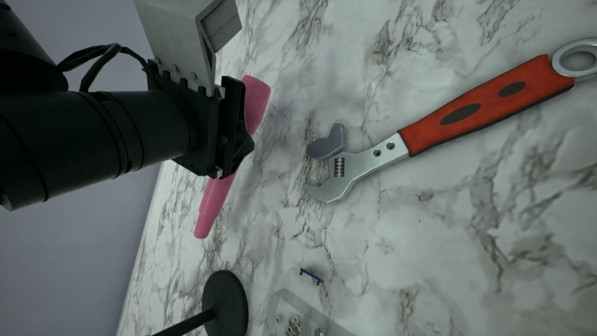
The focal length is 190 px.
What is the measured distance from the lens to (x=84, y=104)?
11.0cm

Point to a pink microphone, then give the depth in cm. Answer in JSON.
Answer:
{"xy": [211, 205], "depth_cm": 27.0}

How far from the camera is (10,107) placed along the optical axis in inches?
3.50

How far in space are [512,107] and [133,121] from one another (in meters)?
0.27

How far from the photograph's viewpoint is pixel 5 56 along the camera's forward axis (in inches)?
3.94

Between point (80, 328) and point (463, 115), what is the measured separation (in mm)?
887

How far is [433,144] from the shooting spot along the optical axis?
175mm

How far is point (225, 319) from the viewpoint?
0.934ft

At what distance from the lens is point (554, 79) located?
0.14 m

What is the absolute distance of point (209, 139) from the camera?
171mm

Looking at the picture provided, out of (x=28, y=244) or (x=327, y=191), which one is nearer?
(x=327, y=191)

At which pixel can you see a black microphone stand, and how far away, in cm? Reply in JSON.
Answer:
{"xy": [223, 312], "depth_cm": 28.8}

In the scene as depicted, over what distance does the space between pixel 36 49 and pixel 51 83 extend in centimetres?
1.9

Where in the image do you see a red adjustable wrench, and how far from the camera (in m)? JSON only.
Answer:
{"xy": [527, 87], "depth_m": 0.143}

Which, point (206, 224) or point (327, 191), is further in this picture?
point (206, 224)

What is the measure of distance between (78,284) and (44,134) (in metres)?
0.63

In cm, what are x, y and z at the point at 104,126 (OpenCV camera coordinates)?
(-11.2, -2.4, 11.3)

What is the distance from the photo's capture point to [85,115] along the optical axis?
10.7 cm

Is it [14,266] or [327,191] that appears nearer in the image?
[327,191]

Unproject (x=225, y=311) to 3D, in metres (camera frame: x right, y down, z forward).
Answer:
(-0.107, 0.212, 0.287)
